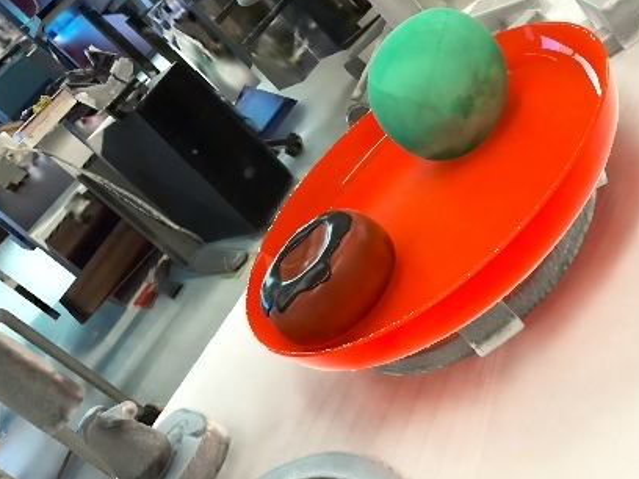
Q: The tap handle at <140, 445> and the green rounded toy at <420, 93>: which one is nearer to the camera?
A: the green rounded toy
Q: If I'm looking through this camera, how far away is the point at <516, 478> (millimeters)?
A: ~216 millimeters
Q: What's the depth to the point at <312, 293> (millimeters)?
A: ~266 millimeters
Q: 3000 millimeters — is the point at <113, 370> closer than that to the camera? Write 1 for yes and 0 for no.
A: 1
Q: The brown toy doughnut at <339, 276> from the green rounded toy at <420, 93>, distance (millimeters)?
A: ~81 millimeters
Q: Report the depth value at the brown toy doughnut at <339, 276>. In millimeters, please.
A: ~265 millimeters
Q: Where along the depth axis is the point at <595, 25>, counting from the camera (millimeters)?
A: ~355 millimeters
